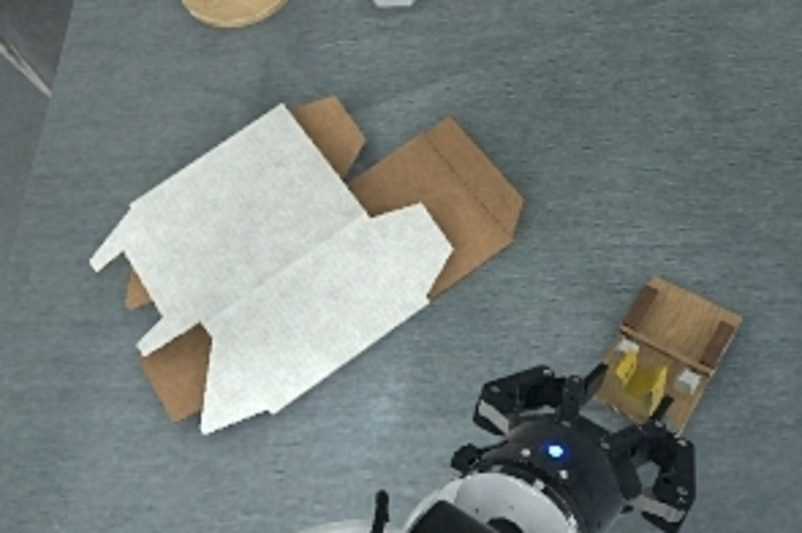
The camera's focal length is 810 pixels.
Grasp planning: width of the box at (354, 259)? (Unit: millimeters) About 207mm.
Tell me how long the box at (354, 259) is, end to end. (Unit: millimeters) About 302mm.
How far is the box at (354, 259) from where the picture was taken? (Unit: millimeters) About 606mm.
